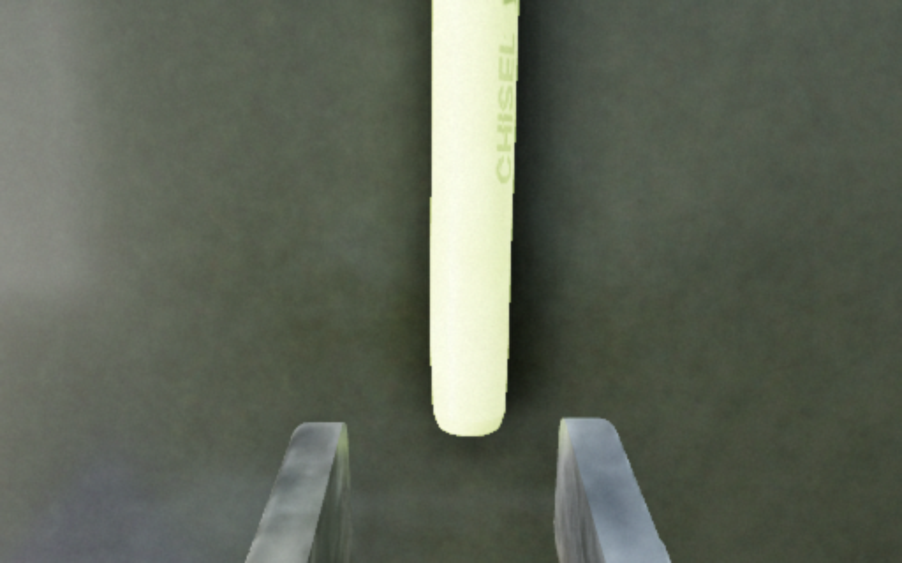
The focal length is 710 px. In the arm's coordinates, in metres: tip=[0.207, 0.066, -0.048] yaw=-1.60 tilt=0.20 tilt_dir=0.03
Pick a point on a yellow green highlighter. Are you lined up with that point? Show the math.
Yellow green highlighter: pixel (471, 277)
Spot straight below the gripper: (455, 418)
Offset right in the picture ≈ 0.002 m
Offset up in the picture ≈ 0.024 m
Picture right, in the arm's axes = (cos(yaw), sin(yaw)) = (cos(-1.60), sin(-1.60)) = (-0.029, -1.000)
Picture up, in the arm's axes = (-sin(yaw), cos(yaw)) = (1.000, -0.029)
Move = offset right * picture right + offset up * picture up = 0.002 * (-0.029, -1.000) + 0.024 * (1.000, -0.029) = (0.024, -0.003) m
New position = tip + move = (0.207, 0.066) + (0.024, -0.003) = (0.231, 0.063) m
Distance to move = sqrt(0.024^2 + (-0.003)^2) = 0.024 m
Lined up (within 0.02 m)? 0.024 >= 0.02, so no
